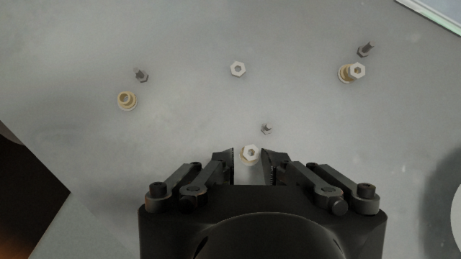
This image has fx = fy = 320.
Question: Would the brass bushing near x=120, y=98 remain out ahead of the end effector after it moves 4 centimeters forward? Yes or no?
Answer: No.

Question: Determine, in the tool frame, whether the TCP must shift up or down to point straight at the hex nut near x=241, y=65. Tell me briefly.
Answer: Shift up.

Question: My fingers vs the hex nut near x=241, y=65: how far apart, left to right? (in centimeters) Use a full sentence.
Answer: Measured left/right from the fingertips, the hex nut near x=241, y=65 sits 0.3 centimeters to the left.

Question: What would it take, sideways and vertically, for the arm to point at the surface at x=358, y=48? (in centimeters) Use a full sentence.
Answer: In its own frame, the gripper should go toward the surface at x=358, y=48 by 9.2 centimeters to the right and 7.5 centimeters up.

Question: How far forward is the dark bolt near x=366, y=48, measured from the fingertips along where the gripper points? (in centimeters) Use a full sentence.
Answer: To be level with the dark bolt near x=366, y=48, the gripper must still advance 3.3 centimeters.

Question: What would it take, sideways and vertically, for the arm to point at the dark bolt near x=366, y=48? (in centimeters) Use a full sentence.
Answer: The sideways and vertical offset from the gripper's axis to the dark bolt near x=366, y=48 is 9.4 centimeters to the right and 7.4 centimeters up.

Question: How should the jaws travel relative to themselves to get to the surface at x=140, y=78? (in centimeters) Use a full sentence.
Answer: The fingertips will meet the surface at x=140, y=78 after a gripper-frame move of 8.4 centimeters to the left, 5.2 centimeters up and 3.2 centimeters forward.

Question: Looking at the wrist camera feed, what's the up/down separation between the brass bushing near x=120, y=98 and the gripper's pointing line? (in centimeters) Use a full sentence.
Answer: The TCP, moving up or down in the tool frame to center on the brass bushing near x=120, y=98, needs to go 3.6 centimeters up.

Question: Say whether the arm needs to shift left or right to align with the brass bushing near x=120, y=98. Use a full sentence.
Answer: To center on the brass bushing near x=120, y=98, the arm must translate left.

